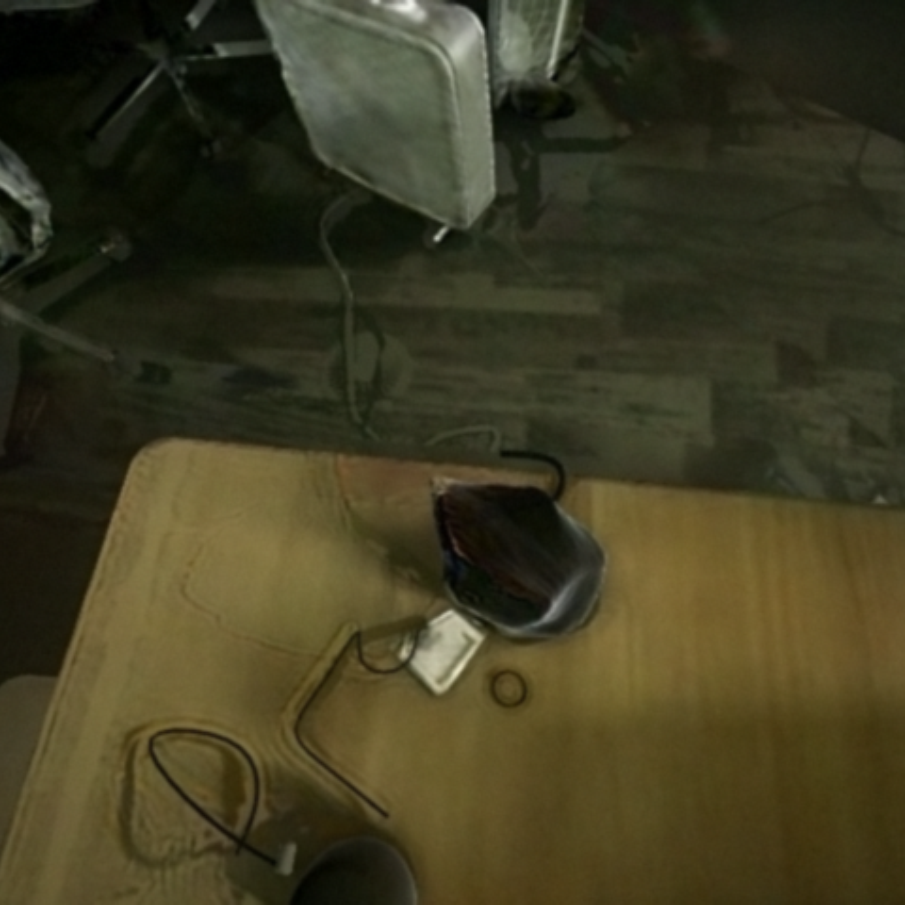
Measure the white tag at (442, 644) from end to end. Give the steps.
Actual size: about 6.6 cm
Edges: (420, 677), (464, 614)
Size in pixels = sqrt((464 - 420)^2 + (677 - 614)^2) = 77 px
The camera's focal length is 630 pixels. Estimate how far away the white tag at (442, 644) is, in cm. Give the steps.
Depth = focal length * actual size / size in pixels = 630 * 6.6 / 77 = 54.0 cm
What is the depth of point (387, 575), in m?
0.590
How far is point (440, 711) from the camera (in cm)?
53.8
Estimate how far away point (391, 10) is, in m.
1.214
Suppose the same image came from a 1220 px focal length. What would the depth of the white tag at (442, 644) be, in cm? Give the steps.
Depth = focal length * actual size / size in pixels = 1220 * 6.6 / 77 = 104.6 cm
